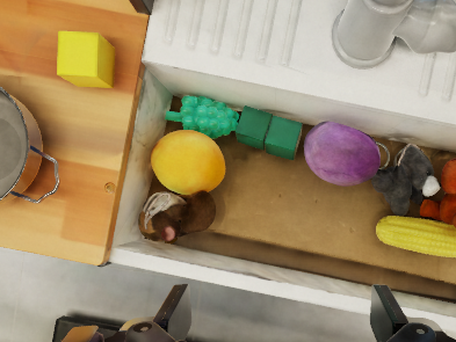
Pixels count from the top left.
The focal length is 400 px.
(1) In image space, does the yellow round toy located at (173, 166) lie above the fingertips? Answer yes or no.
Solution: yes
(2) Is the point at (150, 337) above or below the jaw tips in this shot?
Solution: below
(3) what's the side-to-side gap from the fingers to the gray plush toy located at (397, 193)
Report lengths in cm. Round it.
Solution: right 11 cm
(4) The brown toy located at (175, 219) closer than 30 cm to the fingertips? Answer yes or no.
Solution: yes
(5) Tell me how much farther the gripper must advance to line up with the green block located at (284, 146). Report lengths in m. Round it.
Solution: 0.20 m
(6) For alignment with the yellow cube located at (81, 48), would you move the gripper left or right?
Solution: left
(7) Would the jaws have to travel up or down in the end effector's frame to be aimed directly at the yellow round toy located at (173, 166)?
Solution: up
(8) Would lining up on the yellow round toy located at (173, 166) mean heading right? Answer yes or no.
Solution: no
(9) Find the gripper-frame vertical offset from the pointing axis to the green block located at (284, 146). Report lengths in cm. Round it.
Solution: up 6 cm
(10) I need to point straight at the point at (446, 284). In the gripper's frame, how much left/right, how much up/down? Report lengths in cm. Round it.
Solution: right 17 cm, then down 8 cm
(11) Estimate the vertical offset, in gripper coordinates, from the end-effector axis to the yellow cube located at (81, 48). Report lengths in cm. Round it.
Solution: up 13 cm
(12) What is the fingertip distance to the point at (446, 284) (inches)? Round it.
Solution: 10 in
